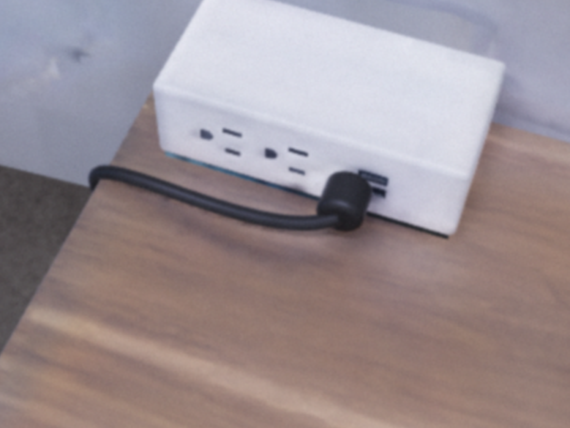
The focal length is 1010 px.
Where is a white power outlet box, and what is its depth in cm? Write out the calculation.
Position in the image: (335, 101)
Endpoints: (169, 59), (481, 152)
Size in the image = sqrt((481 - 169)**2 + (152 - 59)**2) = 326 px
Physical size ~ 13.9 cm
Distance = focal length * physical size / size in the image = 1010 * 13.9 / 326 = 43.1 cm
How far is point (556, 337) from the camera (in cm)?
42.5
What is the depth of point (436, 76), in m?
0.439
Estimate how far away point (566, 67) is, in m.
0.464
